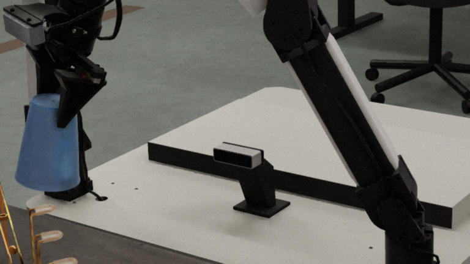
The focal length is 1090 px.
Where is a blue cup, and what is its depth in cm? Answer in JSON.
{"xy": [54, 148], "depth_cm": 135.2}
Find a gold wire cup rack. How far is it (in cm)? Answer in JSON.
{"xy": [12, 250], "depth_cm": 112.8}
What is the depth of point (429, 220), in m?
1.56
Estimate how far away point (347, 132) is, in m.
1.31
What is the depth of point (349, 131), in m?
1.31
